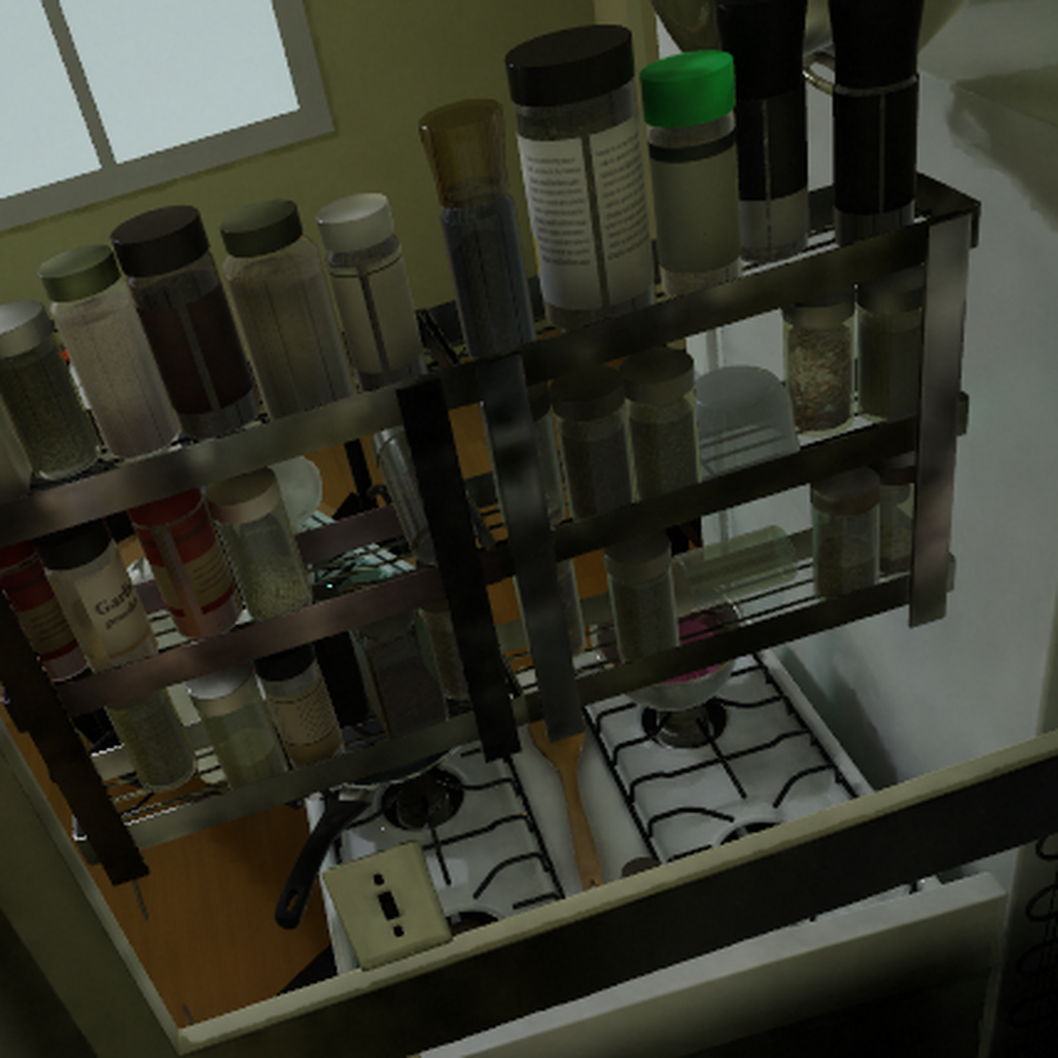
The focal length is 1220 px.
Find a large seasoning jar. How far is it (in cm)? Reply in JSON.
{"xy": [566, 110], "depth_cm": 62.3}
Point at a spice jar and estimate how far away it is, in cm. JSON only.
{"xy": [95, 340], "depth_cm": 65.4}
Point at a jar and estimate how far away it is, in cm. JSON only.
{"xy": [286, 278], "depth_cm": 63.5}
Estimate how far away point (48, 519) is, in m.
0.666
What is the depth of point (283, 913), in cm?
128.1
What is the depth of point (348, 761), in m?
0.812
